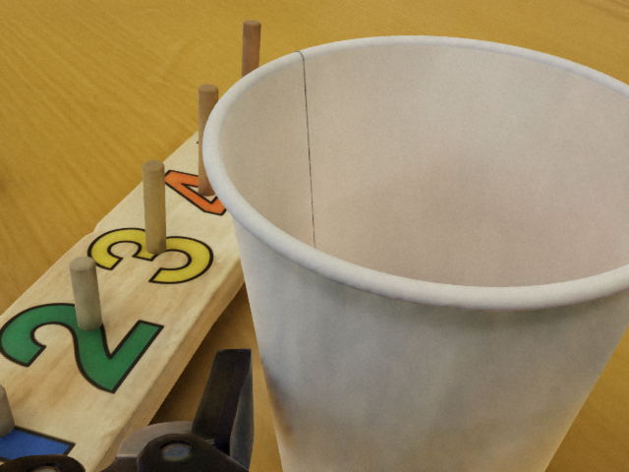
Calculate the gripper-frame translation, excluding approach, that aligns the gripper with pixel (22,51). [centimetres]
19.5 left; 6.0 up
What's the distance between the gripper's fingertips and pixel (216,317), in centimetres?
8.6
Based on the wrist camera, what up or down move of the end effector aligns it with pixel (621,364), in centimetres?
2.9 down
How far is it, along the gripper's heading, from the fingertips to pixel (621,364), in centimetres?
6.0
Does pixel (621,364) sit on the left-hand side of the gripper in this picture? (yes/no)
no
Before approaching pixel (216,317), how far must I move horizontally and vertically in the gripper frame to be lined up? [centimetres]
5.9 left; 1.3 down
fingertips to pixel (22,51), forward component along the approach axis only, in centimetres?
27.9
